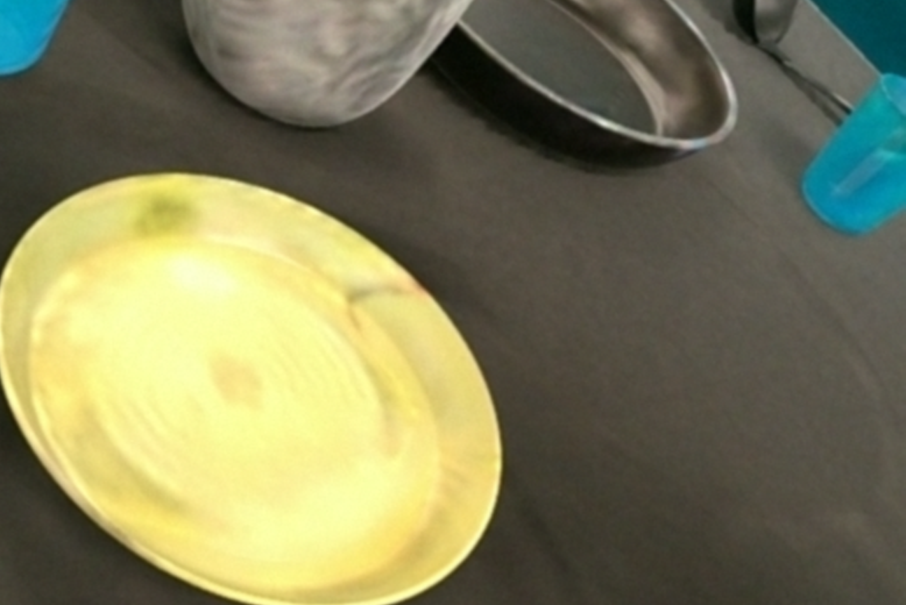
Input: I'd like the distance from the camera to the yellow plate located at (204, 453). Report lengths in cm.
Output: 34.4 centimeters.
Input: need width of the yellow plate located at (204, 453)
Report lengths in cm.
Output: 18.3 centimeters.
